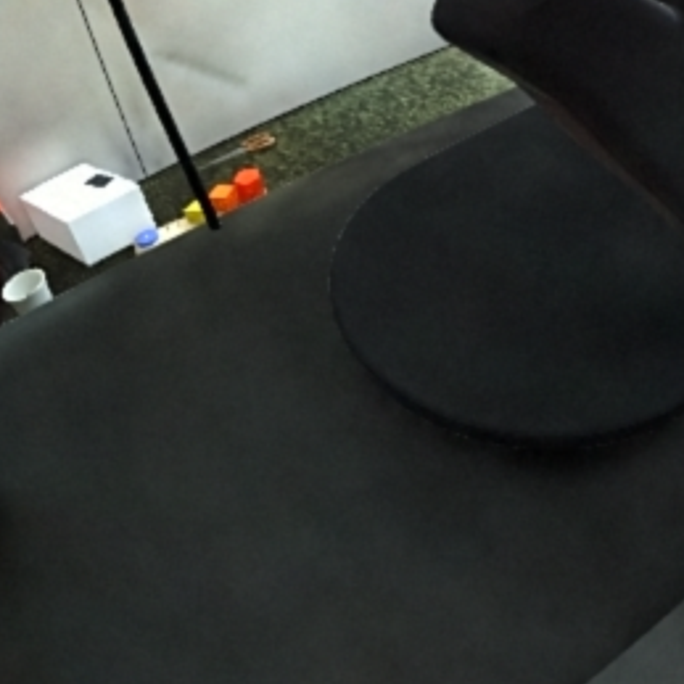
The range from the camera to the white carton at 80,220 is 56.8 in.
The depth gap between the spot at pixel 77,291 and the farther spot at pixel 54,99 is 50.0 in.
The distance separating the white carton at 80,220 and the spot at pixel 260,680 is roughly 57.3 in.
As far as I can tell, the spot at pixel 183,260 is 8.2 in from the camera.
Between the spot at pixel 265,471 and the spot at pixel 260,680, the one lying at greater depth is the spot at pixel 265,471.
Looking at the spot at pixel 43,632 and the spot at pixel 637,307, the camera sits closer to the spot at pixel 43,632.
